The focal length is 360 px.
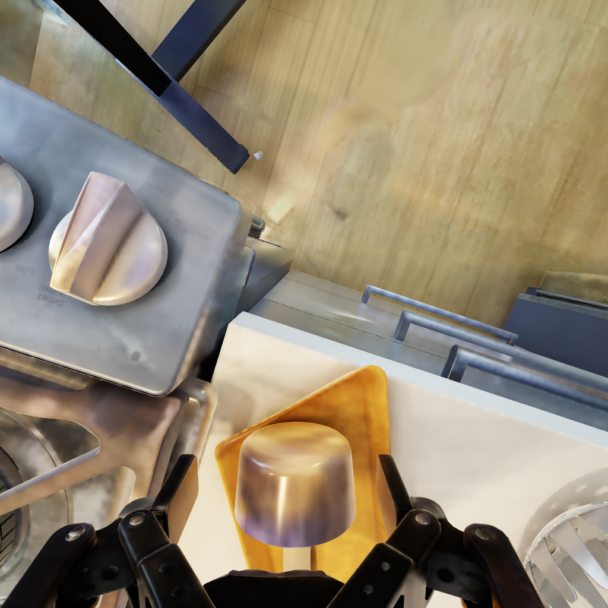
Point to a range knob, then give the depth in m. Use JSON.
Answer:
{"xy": [94, 248], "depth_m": 0.147}

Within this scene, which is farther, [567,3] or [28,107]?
[567,3]

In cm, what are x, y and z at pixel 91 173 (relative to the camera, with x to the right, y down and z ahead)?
(-8.9, -5.5, 15.0)

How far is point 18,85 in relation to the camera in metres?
0.193

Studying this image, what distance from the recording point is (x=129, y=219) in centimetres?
16.4

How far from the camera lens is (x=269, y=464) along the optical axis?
0.154 meters

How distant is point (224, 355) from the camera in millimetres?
202

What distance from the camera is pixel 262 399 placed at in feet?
0.675

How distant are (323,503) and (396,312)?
26.09 inches

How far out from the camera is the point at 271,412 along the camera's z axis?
207mm

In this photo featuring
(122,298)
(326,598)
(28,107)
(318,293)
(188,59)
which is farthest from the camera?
(188,59)

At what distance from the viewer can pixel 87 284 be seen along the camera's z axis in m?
0.153

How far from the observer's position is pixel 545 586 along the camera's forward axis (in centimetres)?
20.8

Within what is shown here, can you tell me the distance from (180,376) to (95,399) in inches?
1.66

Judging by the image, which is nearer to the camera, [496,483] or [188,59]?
[496,483]

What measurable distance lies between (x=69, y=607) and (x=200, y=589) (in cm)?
5.9

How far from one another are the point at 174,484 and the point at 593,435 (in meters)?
0.246

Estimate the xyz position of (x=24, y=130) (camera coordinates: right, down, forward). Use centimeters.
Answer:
(-14.8, -9.2, 18.8)
